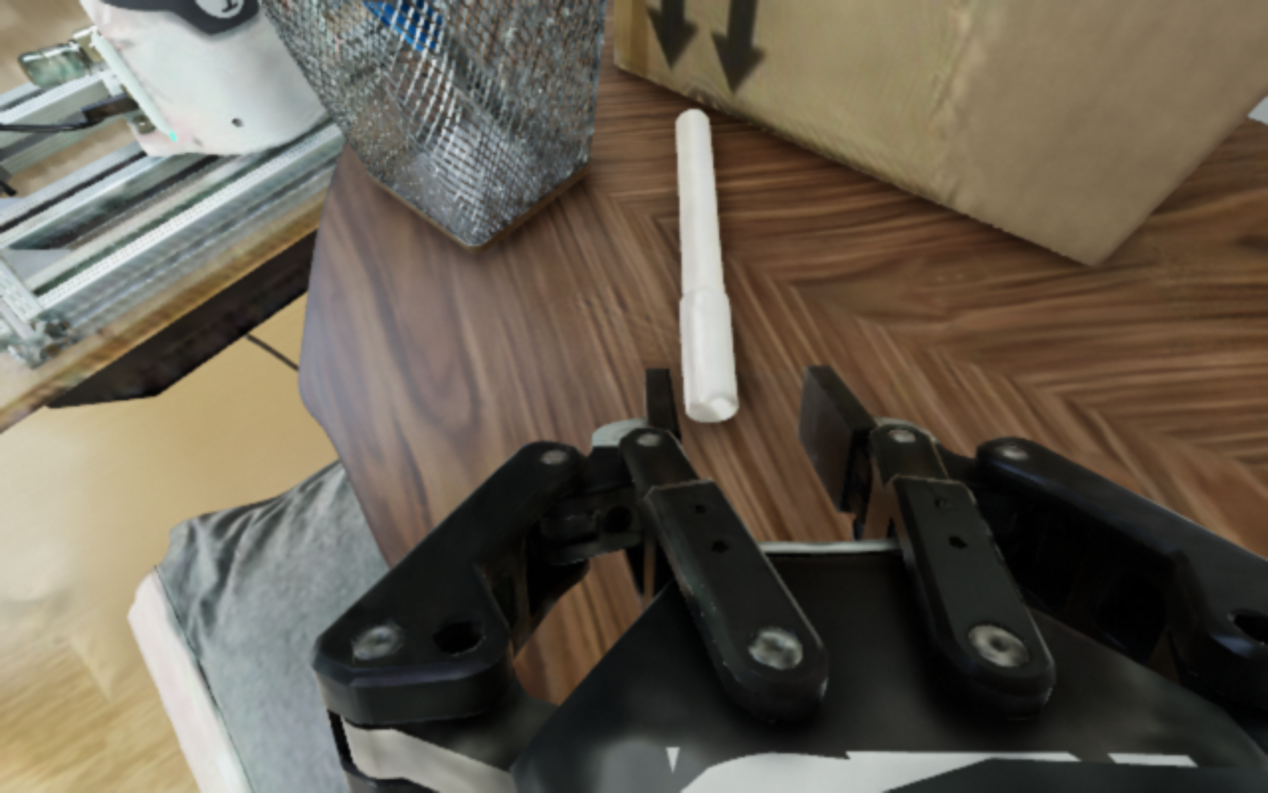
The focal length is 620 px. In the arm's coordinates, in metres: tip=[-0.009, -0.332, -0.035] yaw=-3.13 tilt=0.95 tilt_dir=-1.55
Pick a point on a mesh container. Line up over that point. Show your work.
Mesh container: at (522, 189)
Going straight down, the gripper lands at: (717, 459)
Error right in the picture ≈ -0.070 m
Error up in the picture ≈ 0.105 m
Picture right, in the arm's axes = (cos(yaw), sin(yaw)) = (cos(-3.13), sin(-3.13)) = (-1.000, -0.012)
Picture up, in the arm's axes = (-sin(yaw), cos(yaw)) = (0.012, -1.000)
Move = error right × picture right + error up × picture up = -0.070 × (-1.000, -0.012) + 0.105 × (0.012, -1.000) = (0.071, -0.104) m
Goal = tip + move = (-0.009, -0.332) + (0.071, -0.104) = (0.062, -0.436) m
Distance to move = √(0.071² + (-0.104)²) = 0.126 m
Lined up before moving (within 0.02 m)? 0.126 ≥ 0.02, so no
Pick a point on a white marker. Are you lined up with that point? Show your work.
White marker: at (696, 177)
Going straight down, the gripper lands at: (717, 459)
Error right in the picture ≈ -0.002 m
Error up in the picture ≈ 0.115 m
Picture right, in the arm's axes = (cos(yaw), sin(yaw)) = (cos(-3.13), sin(-3.13)) = (-1.000, -0.012)
Picture up, in the arm's axes = (-sin(yaw), cos(yaw)) = (0.012, -1.000)
Move = error right × picture right + error up × picture up = -0.002 × (-1.000, -0.012) + 0.115 × (0.012, -1.000) = (0.003, -0.115) m
Goal = tip + move = (-0.009, -0.332) + (0.003, -0.115) = (-0.006, -0.447) m
Distance to move = √(0.003² + (-0.115)²) = 0.115 m
Lined up (within 0.02 m)? 0.115 ≥ 0.02, so no
